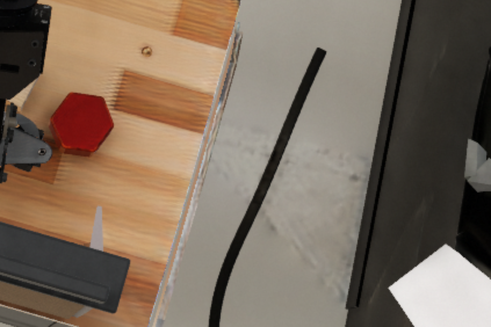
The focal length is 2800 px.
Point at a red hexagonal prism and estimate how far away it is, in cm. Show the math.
Location: (79, 113)
Endpoints: (60, 151), (102, 96)
Span in pixels = sqrt((102 - 60)^2 + (151 - 96)^2) = 69 px
Actual span ≈ 4.9 cm
Distance = focal length * actual span / span in pixels = 2800 * 4.9 / 69 = 198.8 cm
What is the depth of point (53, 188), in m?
1.90
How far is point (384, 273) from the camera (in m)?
2.26
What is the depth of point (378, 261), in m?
2.30
